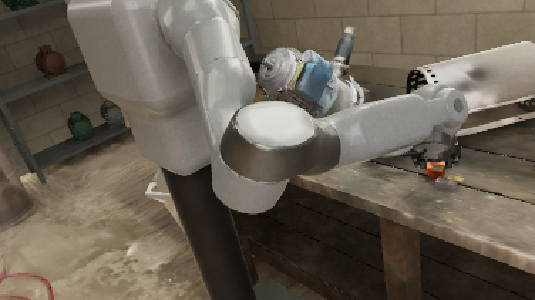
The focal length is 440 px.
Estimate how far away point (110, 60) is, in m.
0.849
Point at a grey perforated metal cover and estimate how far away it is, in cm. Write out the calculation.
Pixel: (498, 80)
Opposite edges: (471, 54), (489, 129)
Apparent size = sqrt((489 - 471)^2 + (129 - 54)^2) = 77 px
True size ≈ 18.9 cm
Depth = focal length * true size / apparent size = 440 * 18.9 / 77 = 108.0 cm
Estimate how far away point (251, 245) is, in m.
2.029
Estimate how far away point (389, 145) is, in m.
0.589
